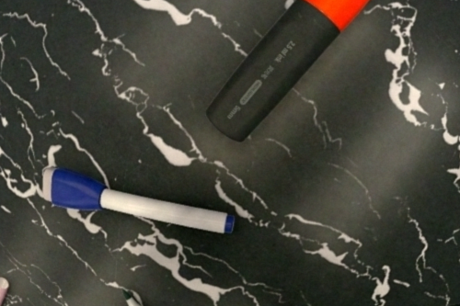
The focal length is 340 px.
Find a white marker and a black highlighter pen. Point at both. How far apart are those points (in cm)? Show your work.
White marker: pixel (202, 222), depth: about 16.3 cm
Black highlighter pen: pixel (264, 73), depth: about 15.1 cm
Difference in the image plane: about 7.8 cm
Depth difference = 16.3 - 15.1 = 1.2 cm
Distance = sqrt(difference in the image plane^2 + depth difference^2) = sqrt(7.8^2 + 1.2^2) = 7.9 cm
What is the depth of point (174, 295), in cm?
17.9
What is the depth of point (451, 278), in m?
0.170
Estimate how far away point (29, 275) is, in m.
0.185
